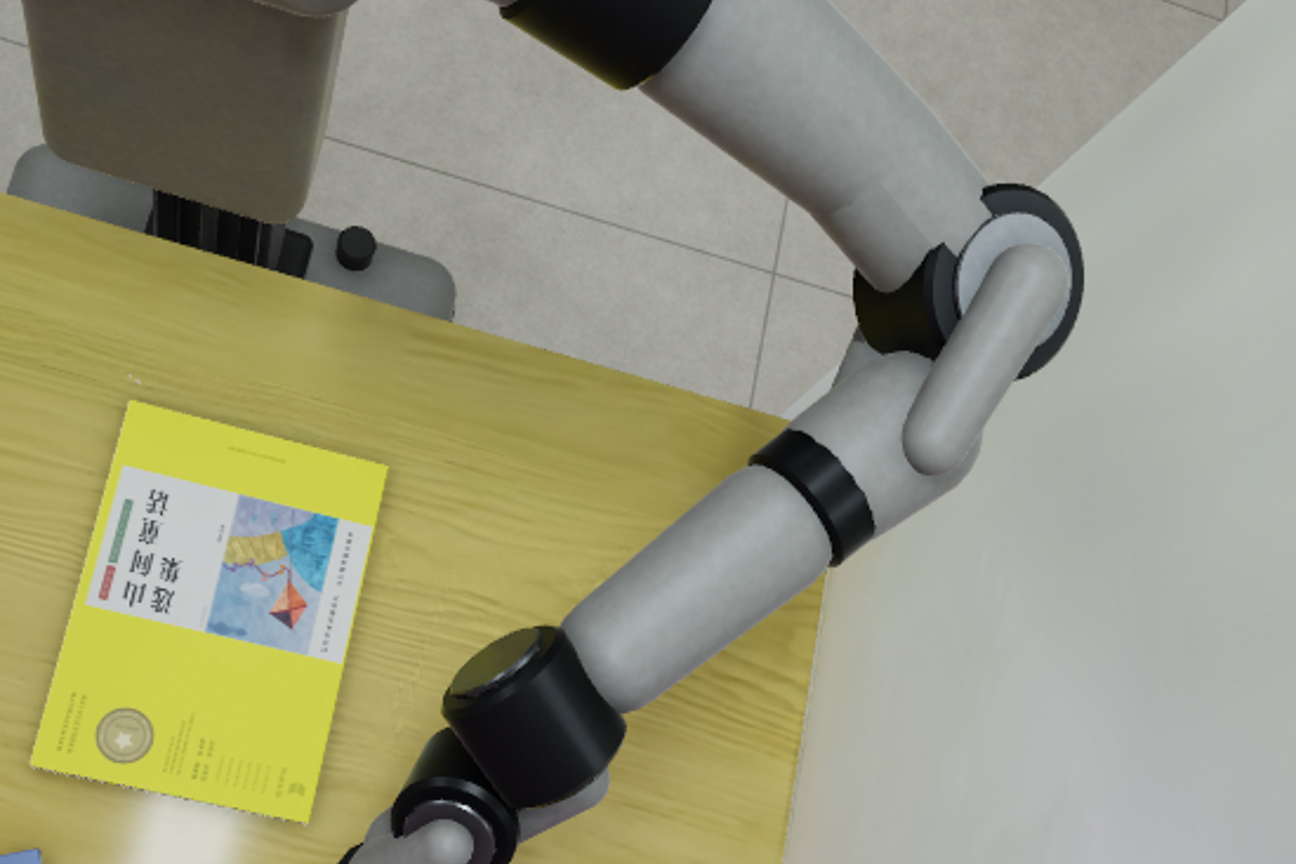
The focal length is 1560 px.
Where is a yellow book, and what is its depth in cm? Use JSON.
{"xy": [217, 523], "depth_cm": 99.8}
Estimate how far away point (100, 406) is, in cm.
100.7
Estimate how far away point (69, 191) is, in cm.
158.7
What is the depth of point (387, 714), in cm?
100.7
